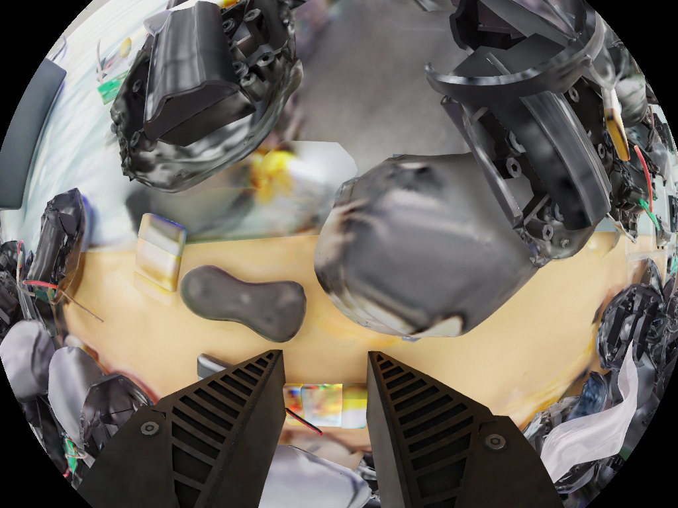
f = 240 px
Distance of the spot at pixel (341, 93) from camera < 12 cm?
Yes.
Distance of the spot at pixel (292, 327) from camera < 20 cm?
Yes.
Distance of the battery located at (148, 278) from camera < 20 cm?
Yes.
Distance of the spot at pixel (258, 153) from camera < 20 cm?
Yes.
Distance of the spot at pixel (416, 153) from camera < 11 cm?
Yes.
Distance of the spot at pixel (483, 231) from camera < 9 cm?
Yes.
